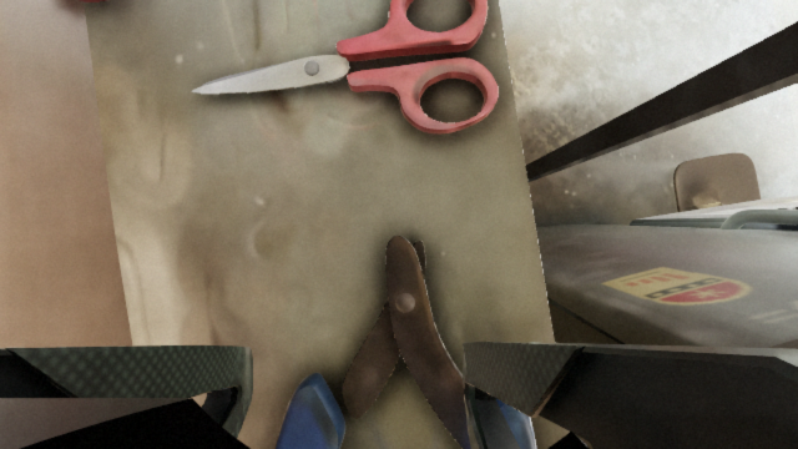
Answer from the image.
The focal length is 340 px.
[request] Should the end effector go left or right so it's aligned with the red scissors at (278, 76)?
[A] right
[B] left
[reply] [B]
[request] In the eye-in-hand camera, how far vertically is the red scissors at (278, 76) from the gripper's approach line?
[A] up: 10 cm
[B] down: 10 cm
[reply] [A]
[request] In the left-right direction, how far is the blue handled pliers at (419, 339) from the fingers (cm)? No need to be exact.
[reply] right: 2 cm
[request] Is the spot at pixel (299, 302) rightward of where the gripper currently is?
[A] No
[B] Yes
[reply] [A]
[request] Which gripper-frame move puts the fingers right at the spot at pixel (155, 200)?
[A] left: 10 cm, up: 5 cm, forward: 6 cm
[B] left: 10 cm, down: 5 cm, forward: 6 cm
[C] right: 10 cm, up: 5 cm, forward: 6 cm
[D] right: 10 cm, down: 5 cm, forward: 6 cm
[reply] [A]
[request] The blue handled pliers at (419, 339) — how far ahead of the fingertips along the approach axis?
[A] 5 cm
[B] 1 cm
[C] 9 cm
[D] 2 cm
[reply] [A]
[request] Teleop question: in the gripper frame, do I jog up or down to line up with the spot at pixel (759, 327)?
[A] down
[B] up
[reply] [A]
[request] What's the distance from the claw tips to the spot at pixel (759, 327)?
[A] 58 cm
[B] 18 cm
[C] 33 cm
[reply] [C]
